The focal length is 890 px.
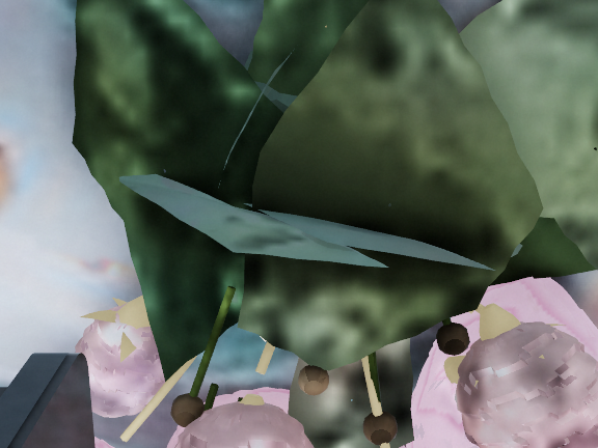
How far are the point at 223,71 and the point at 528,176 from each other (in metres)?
0.059

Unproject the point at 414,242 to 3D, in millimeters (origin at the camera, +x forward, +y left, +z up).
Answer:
(157, -21, -3)

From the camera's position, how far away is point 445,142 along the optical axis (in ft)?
0.516

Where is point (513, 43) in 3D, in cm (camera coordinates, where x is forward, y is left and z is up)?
(16.4, -4.0, 3.4)

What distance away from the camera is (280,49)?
164 millimetres

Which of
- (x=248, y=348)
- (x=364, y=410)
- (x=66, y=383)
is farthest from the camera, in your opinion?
(x=248, y=348)

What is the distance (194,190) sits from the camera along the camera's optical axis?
166 millimetres

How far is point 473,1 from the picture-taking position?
0.611 feet

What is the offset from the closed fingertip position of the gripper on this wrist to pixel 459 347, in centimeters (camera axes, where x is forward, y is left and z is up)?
(2.8, -1.8, 0.3)

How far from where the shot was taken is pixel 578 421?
0.521 feet

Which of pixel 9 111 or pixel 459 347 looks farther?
pixel 9 111

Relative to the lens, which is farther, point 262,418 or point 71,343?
point 71,343

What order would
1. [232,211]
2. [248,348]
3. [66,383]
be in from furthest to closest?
[248,348], [232,211], [66,383]

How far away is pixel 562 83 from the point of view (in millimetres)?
165

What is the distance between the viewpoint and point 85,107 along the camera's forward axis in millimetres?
177

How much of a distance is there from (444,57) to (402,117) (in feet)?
0.043

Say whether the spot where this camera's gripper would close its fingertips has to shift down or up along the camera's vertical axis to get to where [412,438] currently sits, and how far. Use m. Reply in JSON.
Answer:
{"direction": "down", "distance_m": 0.019}

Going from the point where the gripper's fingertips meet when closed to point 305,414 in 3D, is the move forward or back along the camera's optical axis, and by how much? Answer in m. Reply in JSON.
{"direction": "forward", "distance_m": 0.048}

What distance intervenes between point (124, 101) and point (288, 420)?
2.71 inches

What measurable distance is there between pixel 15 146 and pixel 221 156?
62 mm

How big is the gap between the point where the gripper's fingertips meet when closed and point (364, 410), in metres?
0.047

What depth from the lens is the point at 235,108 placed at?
0.546 feet

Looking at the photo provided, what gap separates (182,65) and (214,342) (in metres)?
0.053

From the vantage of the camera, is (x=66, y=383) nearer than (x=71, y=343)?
Yes

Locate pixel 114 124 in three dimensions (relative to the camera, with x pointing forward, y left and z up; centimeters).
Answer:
(17.5, 3.6, 1.9)

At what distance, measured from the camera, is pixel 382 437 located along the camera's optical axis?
176mm

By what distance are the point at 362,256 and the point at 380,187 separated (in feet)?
0.064
